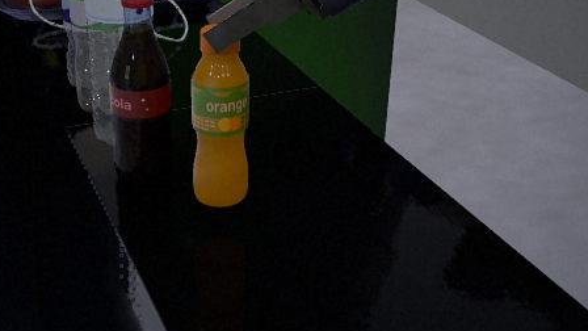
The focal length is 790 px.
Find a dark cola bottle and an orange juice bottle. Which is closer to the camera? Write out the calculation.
Dark cola bottle: at (143, 117), depth ≈ 73.6 cm
Orange juice bottle: at (211, 105), depth ≈ 64.9 cm
Depths: 64.9 < 73.6
Answer: orange juice bottle
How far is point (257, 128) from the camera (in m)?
0.898
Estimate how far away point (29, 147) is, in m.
1.419
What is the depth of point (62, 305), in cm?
130.3
